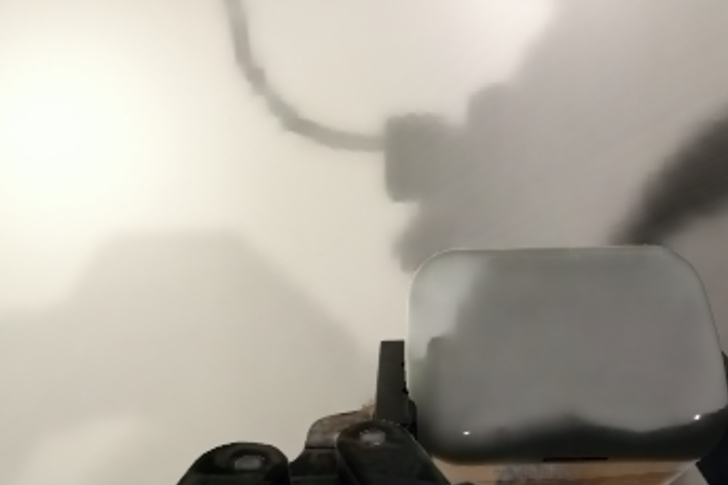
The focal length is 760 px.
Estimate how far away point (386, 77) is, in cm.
30.7
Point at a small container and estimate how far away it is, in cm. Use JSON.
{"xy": [492, 339], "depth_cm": 13.3}
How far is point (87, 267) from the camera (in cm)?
29.8
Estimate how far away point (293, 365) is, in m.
0.326
